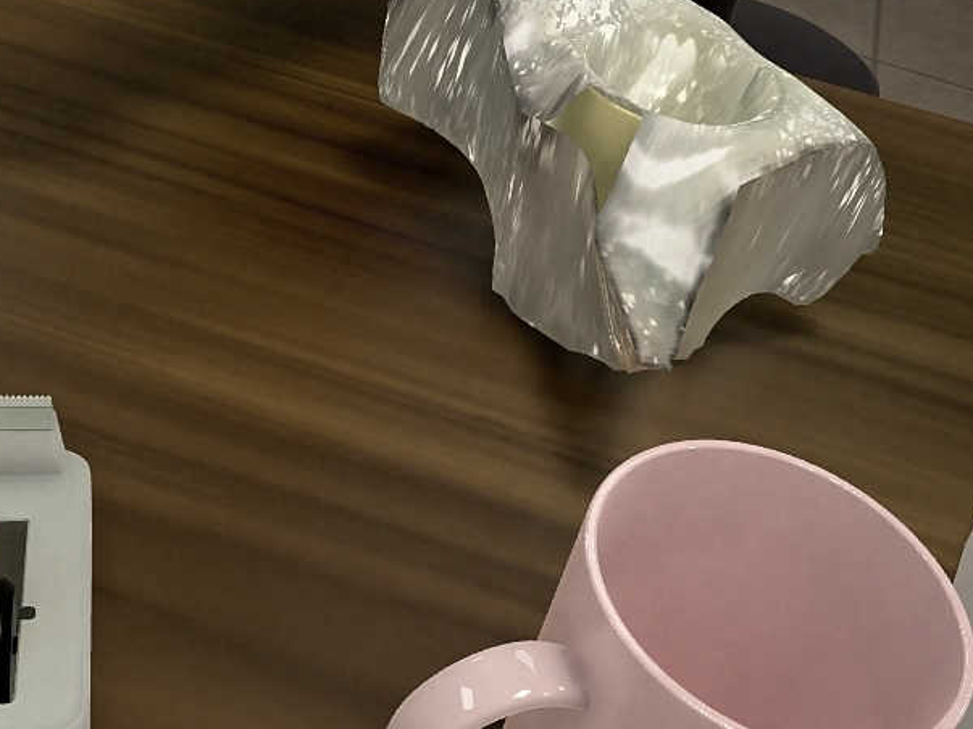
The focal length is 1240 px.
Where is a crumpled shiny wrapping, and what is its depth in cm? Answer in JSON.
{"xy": [610, 241], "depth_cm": 39.6}
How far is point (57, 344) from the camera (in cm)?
41.3
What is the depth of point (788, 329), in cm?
48.9
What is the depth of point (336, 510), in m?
0.376
